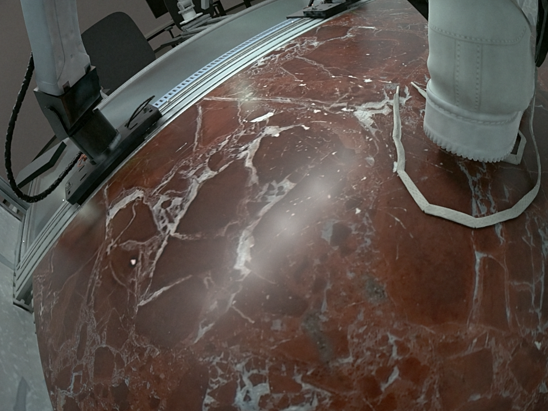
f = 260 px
(1) Give the depth of the white shoe seen at <476, 57> relative to the camera. In meters, please.
Solution: I'd estimate 0.085 m.
(2) Depth of the point at <490, 280> from the viewer, in meters?
Solution: 0.111 m, roughly.
(3) How far is the white shoelace seen at <471, 223> from where the picture was taken, in meters?
Solution: Estimated at 0.133 m.
(4) How far does the point at <390, 72> lie from the point of view of this shot, in meters?
Solution: Roughly 0.261 m.
(5) From where this photo was taken, how far away is the point at <393, 121>, in meters?
Solution: It's 0.210 m away.
(6) How far does the point at <274, 239> lie from the point of view of this shot, in meters?
Solution: 0.178 m from the camera.
(7) Which has the larger distance to the camera, the point at <464, 293> or the point at <368, 1>?
Solution: Probably the point at <368, 1>.
